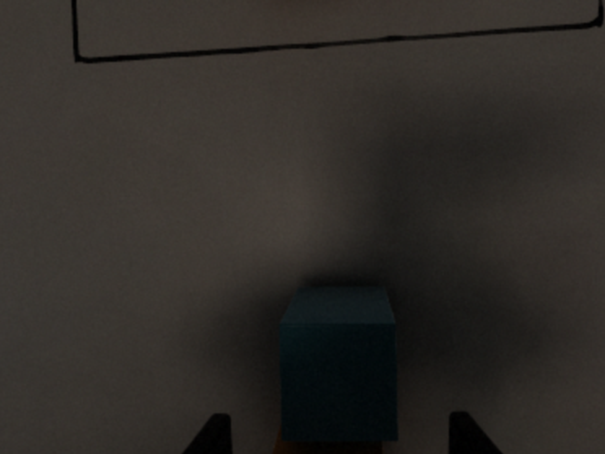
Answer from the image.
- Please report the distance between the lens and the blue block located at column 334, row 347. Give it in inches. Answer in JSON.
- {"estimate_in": 5.1}
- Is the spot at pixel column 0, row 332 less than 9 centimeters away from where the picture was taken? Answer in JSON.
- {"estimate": false}
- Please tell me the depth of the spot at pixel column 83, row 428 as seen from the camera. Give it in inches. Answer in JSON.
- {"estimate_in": 7.7}
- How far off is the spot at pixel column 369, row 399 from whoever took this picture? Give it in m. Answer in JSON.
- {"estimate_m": 0.131}
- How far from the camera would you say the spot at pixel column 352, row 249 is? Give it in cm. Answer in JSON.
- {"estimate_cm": 16.5}
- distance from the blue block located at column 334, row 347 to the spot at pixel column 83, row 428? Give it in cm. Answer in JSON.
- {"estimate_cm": 13.7}
